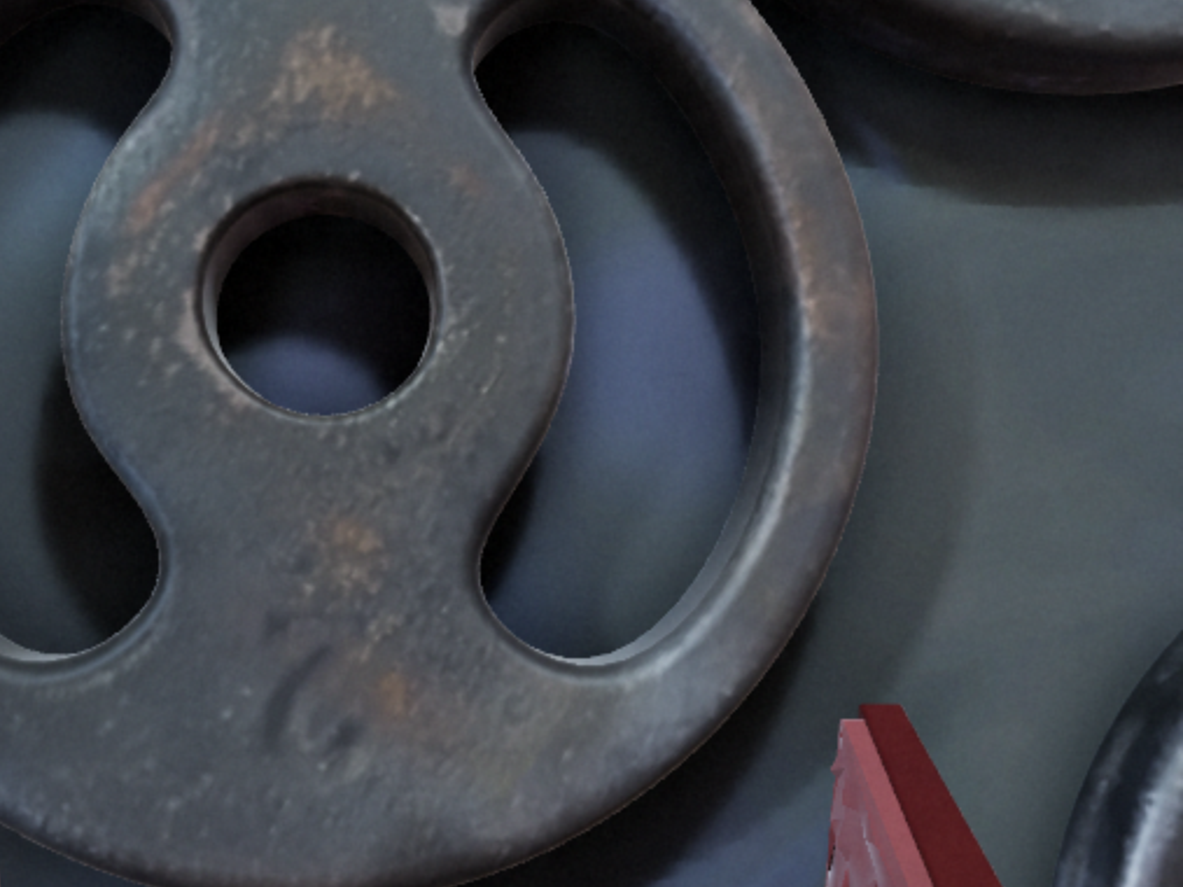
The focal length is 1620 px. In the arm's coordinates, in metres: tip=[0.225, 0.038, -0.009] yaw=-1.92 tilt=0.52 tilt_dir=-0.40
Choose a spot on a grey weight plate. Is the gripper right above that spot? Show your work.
Grey weight plate: pixel (299, 31)
Where the gripper would land: (402, 752)
Error right in the picture ≈ -0.014 m
Error up in the picture ≈ 0.092 m
Picture right, in the arm's axes = (cos(yaw), sin(yaw)) = (cos(-1.92), sin(-1.92)) = (-0.342, -0.940)
Picture up, in the arm's axes = (-sin(yaw), cos(yaw)) = (0.940, -0.342)
Move = error right × picture right + error up × picture up = -0.014 × (-0.342, -0.940) + 0.092 × (0.940, -0.342) = (0.091, -0.018) m
New position = tip + move = (0.225, 0.038) + (0.091, -0.018) = (0.316, 0.020) m
Length of the move = √(0.091² + (-0.018)²) = 0.093 m
Lined up (within 0.02 m)? 0.093 ≥ 0.02, so no
